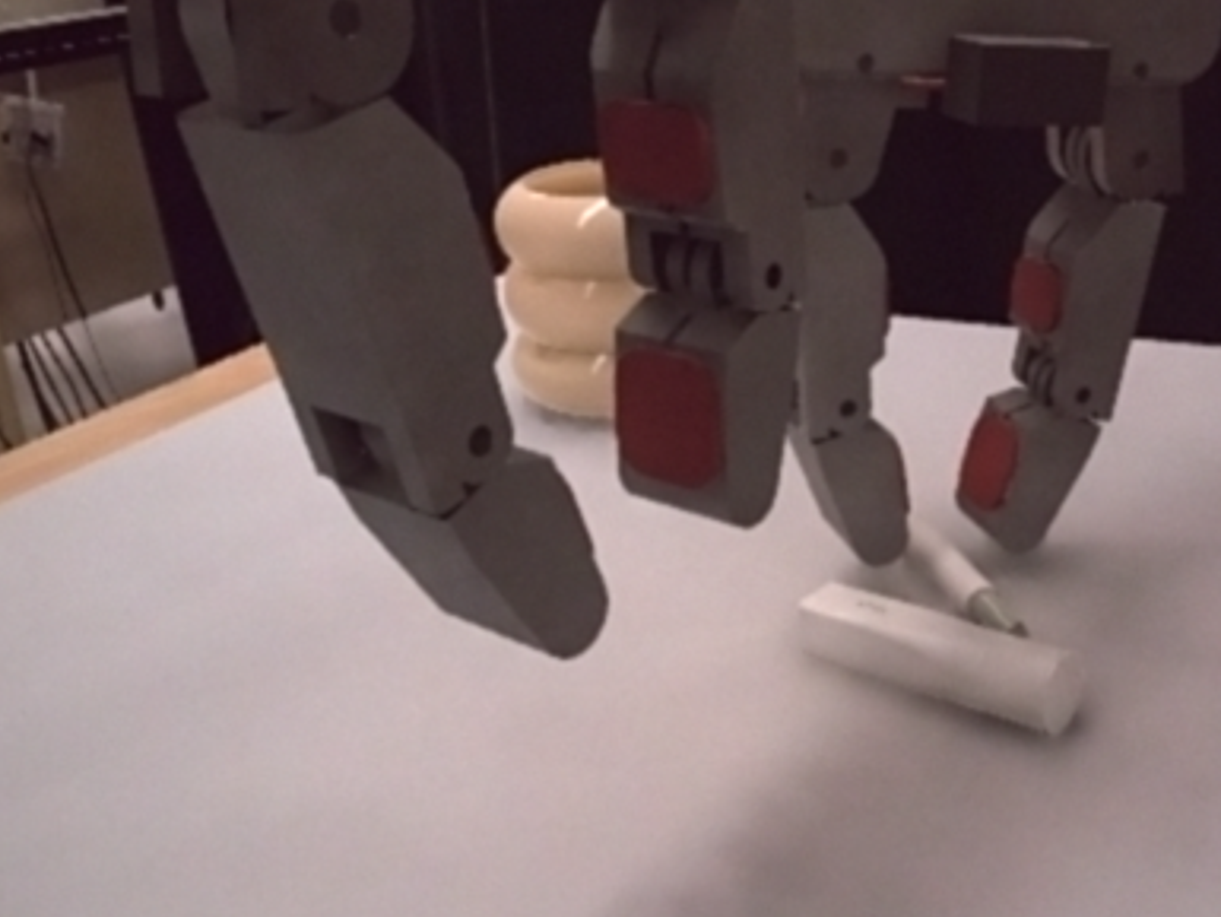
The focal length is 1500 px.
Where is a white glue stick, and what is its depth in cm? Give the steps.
Pixel: (943, 671)
Endpoints: (883, 678), (907, 603)
Span in pixels = √((907 − 883)² + (678 − 603)²) = 79 px
Physical span ≈ 2.4 cm
Depth = focal length × physical span ÷ span in pixels = 1500 × 2.4 ÷ 79 = 45.6 cm
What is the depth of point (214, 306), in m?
1.73
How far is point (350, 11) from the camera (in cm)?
23.2
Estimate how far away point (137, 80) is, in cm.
24.5
